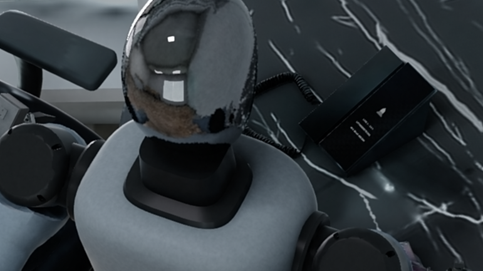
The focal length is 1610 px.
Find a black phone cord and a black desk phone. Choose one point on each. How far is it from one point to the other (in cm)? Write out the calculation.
Black phone cord: pixel (287, 79), depth: about 267.1 cm
Black desk phone: pixel (362, 147), depth: about 252.6 cm
Gap across the image: about 14.6 cm
Depth gap = 267.1 - 252.6 = 14.5 cm
Total distance = sqrt(gap across the image^2 + depth gap^2) = sqrt(14.6^2 + 14.5^2) = 20.6 cm
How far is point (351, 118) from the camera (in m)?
2.556
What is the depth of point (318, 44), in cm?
273.1
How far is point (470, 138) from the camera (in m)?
2.573
